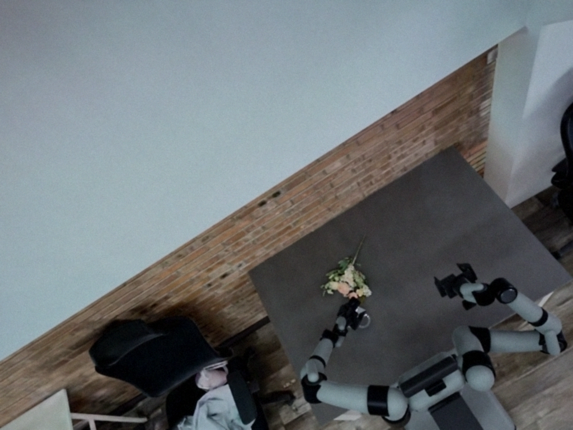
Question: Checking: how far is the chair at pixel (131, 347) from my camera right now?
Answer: 203 cm

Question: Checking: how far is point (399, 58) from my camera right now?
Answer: 141 cm

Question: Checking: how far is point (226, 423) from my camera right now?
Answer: 224 cm

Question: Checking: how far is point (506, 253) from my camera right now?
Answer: 192 cm

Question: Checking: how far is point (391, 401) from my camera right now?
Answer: 132 cm

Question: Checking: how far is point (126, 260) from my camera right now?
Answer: 158 cm

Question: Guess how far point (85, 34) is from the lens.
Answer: 93 cm

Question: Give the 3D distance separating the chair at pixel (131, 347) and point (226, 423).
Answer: 63 cm

